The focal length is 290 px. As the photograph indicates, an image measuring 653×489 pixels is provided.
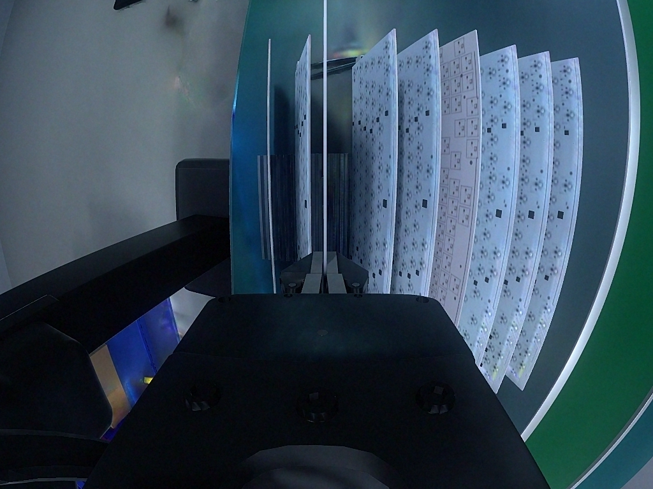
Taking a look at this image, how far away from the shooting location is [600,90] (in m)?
0.250

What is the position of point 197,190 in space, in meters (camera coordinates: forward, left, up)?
(1.018, 0.491, 0.207)

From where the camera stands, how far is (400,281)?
31.5cm

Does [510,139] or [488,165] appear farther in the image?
[488,165]

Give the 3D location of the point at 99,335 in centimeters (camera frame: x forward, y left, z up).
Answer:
(46.5, 48.1, -19.3)

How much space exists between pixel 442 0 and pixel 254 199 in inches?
15.67

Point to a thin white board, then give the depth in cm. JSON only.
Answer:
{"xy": [324, 61], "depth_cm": 13.1}

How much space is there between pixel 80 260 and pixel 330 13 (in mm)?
733

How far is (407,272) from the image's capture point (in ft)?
0.980

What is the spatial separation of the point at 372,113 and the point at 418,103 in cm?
4.8

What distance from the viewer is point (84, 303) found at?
1.397ft

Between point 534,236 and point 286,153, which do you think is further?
point 286,153

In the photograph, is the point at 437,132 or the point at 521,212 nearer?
the point at 437,132

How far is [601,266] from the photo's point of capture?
0.321 metres

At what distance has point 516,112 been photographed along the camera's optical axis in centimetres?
19.9

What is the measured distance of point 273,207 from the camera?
38.2cm

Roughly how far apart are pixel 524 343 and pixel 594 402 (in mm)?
476

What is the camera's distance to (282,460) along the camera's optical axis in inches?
0.89
